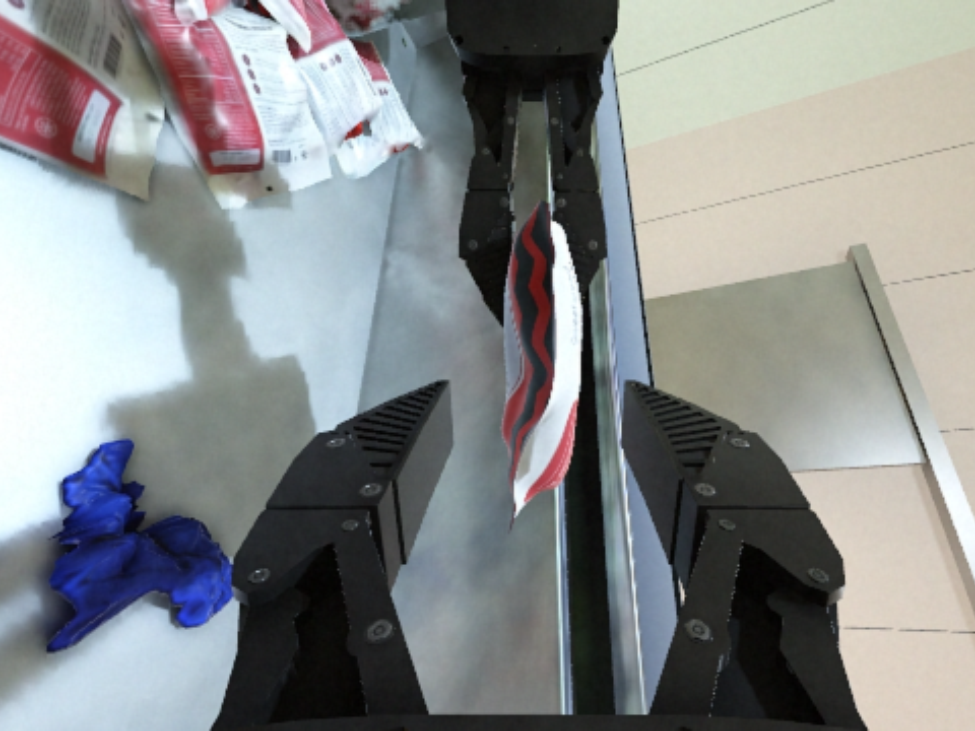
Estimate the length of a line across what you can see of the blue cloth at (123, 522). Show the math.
True span ≈ 9.8 cm
Edge pixels: (109, 443), (137, 600)
Span in pixels = √((137 − 109)² + (600 − 443)²) = 159 px
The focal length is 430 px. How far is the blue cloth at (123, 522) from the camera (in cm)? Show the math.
Distance from the camera = focal length × true span / span in pixels = 430 × 9.8 / 159 = 26.5 cm
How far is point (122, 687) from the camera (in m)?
0.267
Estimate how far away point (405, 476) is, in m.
0.108
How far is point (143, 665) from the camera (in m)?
0.277
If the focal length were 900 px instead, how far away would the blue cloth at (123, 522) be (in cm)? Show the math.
Distance from the camera = focal length × true span / span in pixels = 900 × 9.8 / 159 = 55.5 cm
